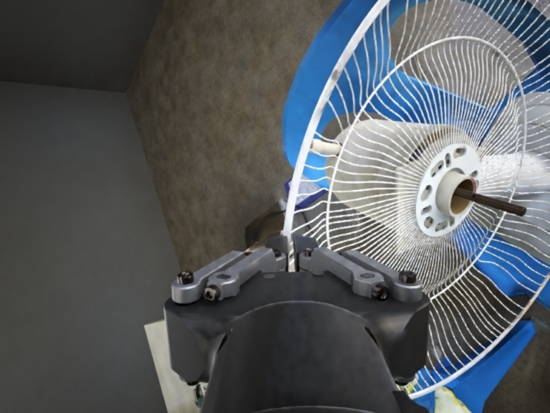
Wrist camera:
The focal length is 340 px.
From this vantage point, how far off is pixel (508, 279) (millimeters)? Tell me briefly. Depth: 647 mm.
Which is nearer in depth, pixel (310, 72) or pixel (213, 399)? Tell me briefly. That's pixel (213, 399).
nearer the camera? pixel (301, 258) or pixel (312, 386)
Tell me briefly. Pixel (312, 386) is closer.
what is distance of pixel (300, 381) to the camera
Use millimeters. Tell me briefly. Its depth is about 63 mm.
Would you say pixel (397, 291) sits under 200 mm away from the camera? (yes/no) yes
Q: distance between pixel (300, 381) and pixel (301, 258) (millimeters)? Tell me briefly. roughly 102 mm
